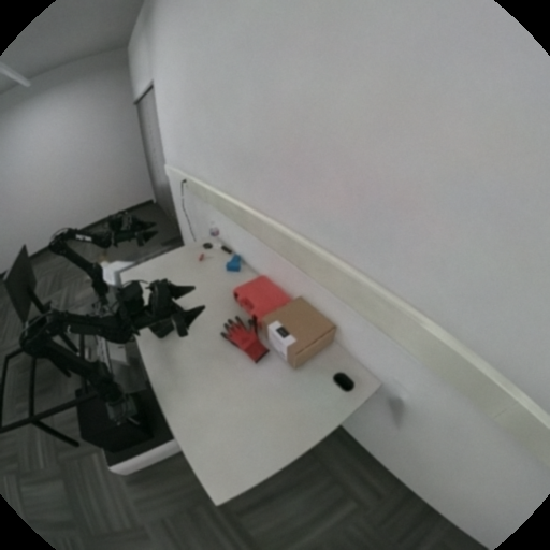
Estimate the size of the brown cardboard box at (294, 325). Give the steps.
Actual span: about 26.2 cm
Endpoints: (279, 307), (318, 353)
Span in pixels = sqrt((318 - 279)^2 + (353 - 307)^2) = 60 px
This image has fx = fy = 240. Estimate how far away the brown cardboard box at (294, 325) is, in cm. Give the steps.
Depth = focal length * actual span / span in pixels = 240 * 26.2 / 60 = 104.8 cm
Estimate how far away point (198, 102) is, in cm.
116.7
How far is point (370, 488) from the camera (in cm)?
98.7
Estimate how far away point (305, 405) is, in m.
0.815
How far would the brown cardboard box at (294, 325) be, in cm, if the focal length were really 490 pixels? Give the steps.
Depth = focal length * actual span / span in pixels = 490 * 26.2 / 60 = 214.0 cm
